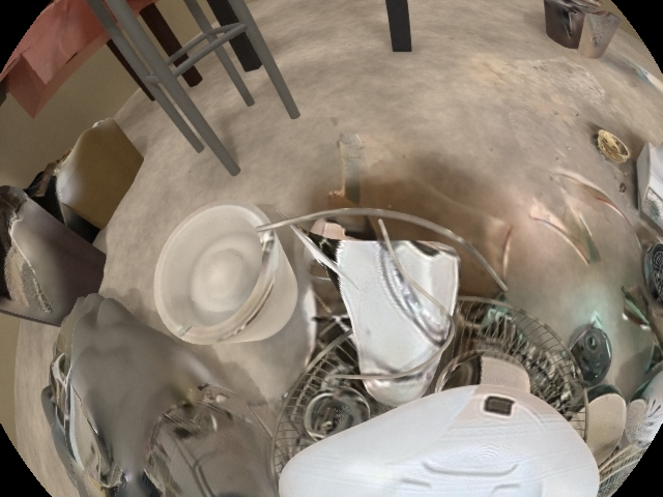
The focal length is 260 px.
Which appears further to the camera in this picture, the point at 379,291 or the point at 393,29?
the point at 393,29

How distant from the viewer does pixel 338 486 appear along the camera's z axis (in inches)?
4.87

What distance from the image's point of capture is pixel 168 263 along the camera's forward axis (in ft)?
0.82

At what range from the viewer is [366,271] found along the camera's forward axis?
20.2 centimetres

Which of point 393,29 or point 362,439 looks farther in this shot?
point 393,29

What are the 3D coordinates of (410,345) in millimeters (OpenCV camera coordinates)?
(64, 78, 192)

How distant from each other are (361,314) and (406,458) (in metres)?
0.12

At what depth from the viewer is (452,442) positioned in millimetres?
121

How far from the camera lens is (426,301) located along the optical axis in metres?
0.20

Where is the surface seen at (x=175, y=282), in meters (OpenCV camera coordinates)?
(-0.179, 0.039, 0.257)

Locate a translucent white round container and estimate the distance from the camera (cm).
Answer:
(217, 258), 26.1 cm

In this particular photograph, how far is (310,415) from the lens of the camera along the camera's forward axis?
220 millimetres

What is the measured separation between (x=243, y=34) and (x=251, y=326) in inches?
31.04

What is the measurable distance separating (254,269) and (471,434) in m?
0.25

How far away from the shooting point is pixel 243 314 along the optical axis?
0.21m

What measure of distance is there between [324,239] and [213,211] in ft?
0.45

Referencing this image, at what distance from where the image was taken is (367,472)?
0.409 feet

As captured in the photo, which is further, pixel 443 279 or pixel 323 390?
pixel 323 390
